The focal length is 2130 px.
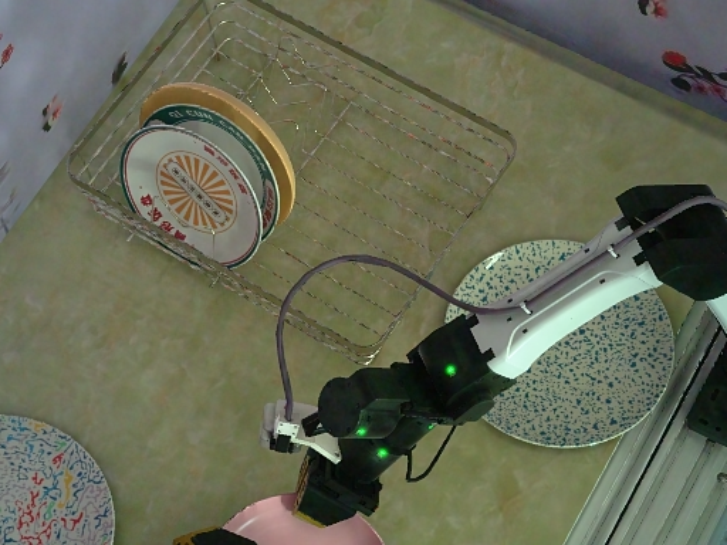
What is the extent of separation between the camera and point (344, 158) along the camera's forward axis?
242.3cm

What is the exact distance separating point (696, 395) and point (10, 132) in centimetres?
78.5

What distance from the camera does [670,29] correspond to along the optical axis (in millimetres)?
2442

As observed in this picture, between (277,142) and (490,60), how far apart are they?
0.380 meters

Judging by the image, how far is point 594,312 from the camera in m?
1.944

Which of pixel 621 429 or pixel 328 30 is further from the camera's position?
pixel 328 30

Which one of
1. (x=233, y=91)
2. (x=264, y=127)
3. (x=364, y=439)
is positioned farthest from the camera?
(x=233, y=91)

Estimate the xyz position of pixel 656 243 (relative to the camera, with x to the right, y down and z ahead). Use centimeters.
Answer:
(26.6, -2.6, 193.5)

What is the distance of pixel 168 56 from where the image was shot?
2480 millimetres

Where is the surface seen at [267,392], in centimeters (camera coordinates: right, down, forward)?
(-10.3, 12.8, 228.1)

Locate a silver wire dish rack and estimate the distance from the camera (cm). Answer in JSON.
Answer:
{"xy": [168, 236], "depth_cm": 224.3}

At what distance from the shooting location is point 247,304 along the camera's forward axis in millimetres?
2330

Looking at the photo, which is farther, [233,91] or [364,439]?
[233,91]

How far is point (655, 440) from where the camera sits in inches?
90.09

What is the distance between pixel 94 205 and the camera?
2.348m

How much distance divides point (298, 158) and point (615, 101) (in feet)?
1.232

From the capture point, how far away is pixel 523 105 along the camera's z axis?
2.465 m

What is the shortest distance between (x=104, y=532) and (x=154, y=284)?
0.976ft
